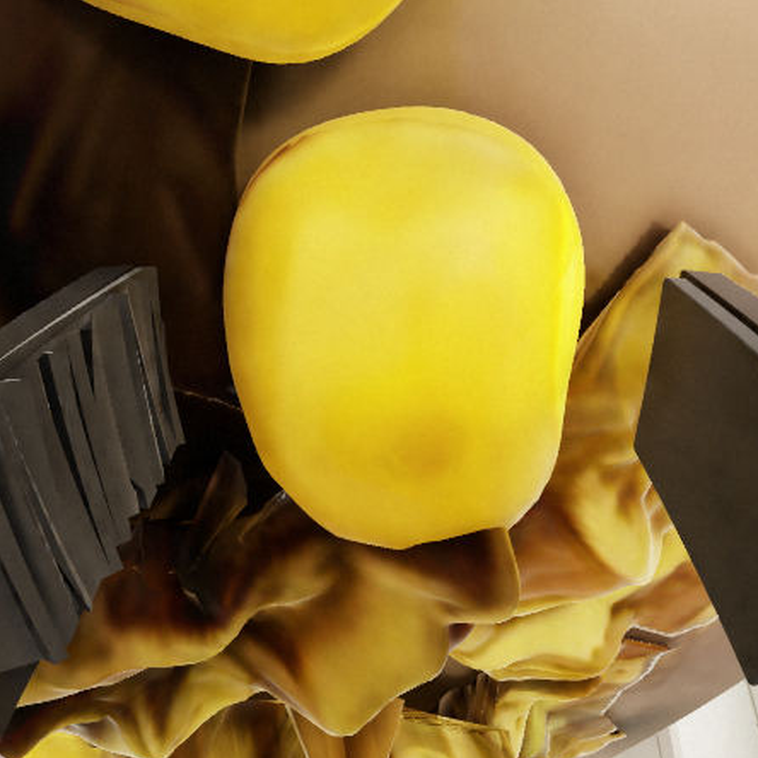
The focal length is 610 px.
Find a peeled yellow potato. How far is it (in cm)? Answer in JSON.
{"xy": [425, 304], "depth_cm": 6.8}
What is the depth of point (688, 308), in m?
0.068
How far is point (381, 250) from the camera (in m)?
0.067
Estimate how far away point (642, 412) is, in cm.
8.4
